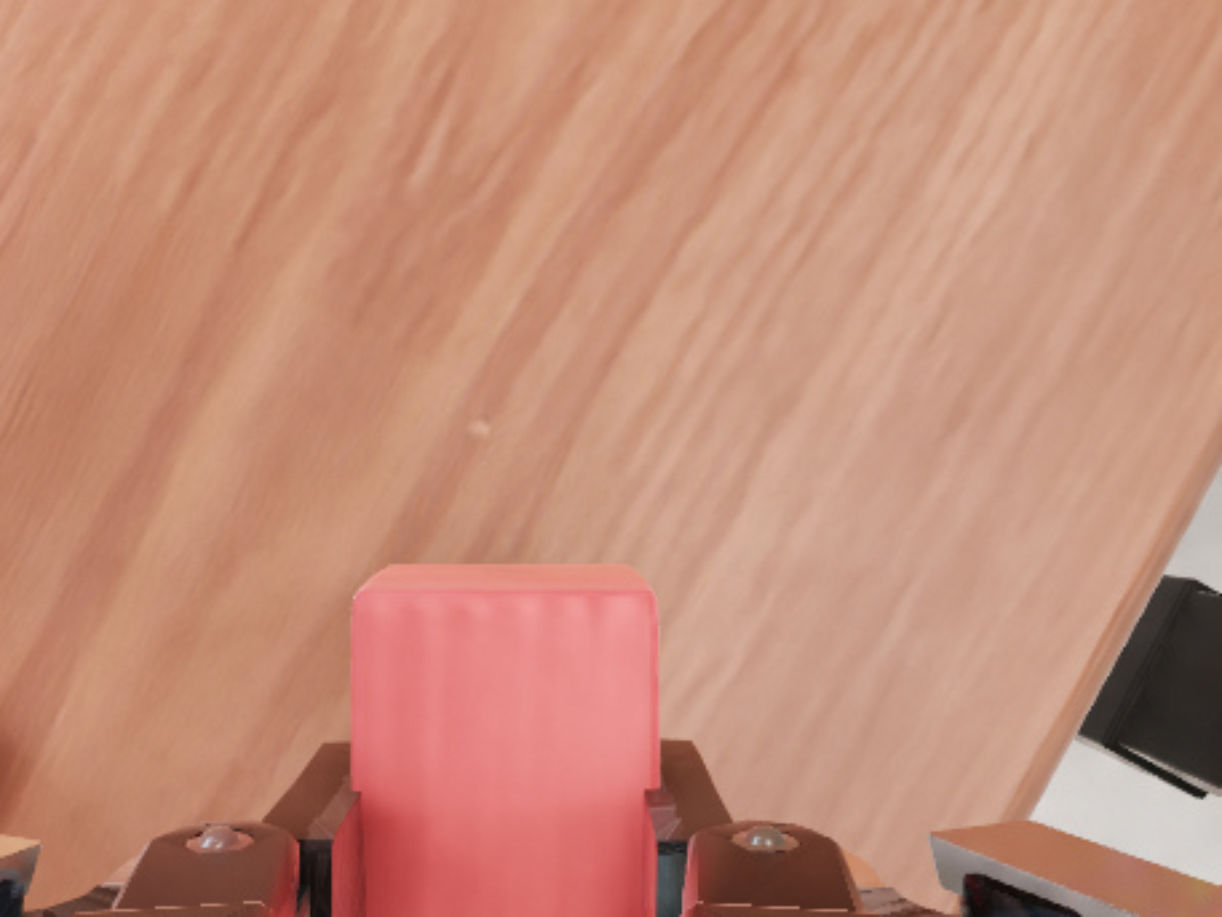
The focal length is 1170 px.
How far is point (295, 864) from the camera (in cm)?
8.6
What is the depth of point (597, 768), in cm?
11.1
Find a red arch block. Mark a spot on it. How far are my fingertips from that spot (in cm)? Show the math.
Where the fingertips would meet: at (509, 828), depth ~ 13.3 cm
Red arch block: at (485, 781), depth ~ 11.1 cm
Ahead = object depth - fingertip depth = 11.1 - 13.3 = -2.2 cm
Right of the fingertips ~ -0.2 cm
Down from the fingertips ~ -1.1 cm
Straight-line distance = sqrt(ahead**2 + right**2 + down**2) = sqrt((-2.2)**2 + (-0.2)**2 + (-1.1)**2) = 2.5 cm
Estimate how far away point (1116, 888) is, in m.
0.075
